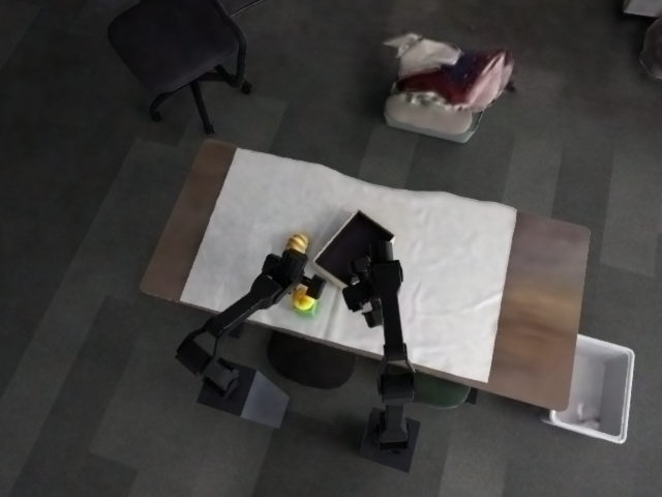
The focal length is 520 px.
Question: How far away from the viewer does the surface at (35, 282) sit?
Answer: 2.57 meters

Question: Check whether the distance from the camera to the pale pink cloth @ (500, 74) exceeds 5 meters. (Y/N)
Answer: N

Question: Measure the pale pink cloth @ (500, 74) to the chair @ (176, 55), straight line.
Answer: 1.62 meters

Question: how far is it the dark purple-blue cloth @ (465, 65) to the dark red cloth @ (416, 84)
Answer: 0.30 meters

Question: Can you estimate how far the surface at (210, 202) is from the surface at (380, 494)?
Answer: 1.38 meters

